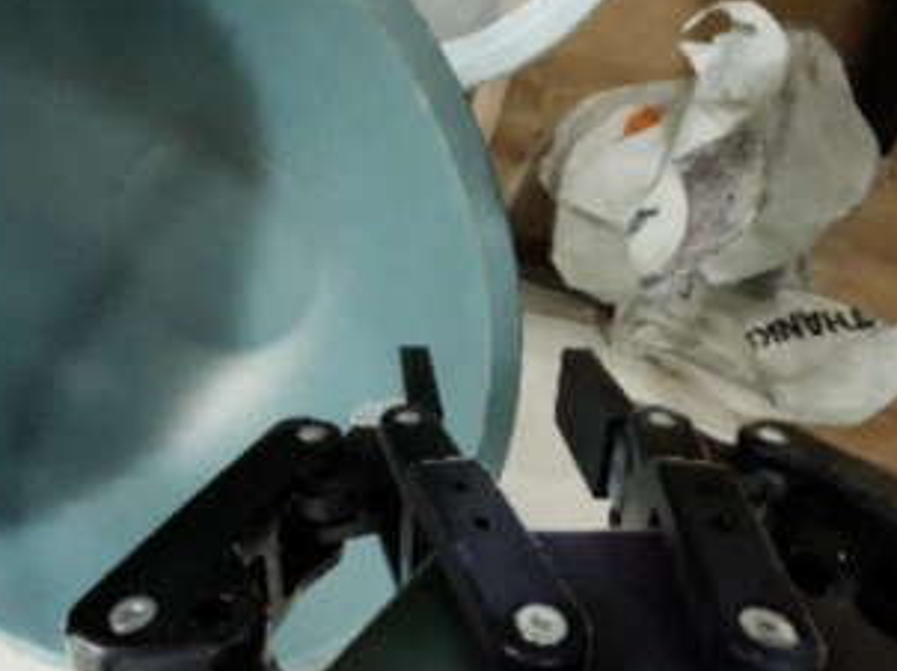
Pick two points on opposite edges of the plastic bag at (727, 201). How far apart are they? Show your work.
Actual size: about 27.3 cm
Edge pixels: (637, 83), (777, 266)
Apparent size = sqrt((777 - 637)^2 + (266 - 83)^2) = 230 px
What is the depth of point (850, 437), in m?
1.14
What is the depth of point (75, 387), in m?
0.33
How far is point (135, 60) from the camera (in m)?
0.28
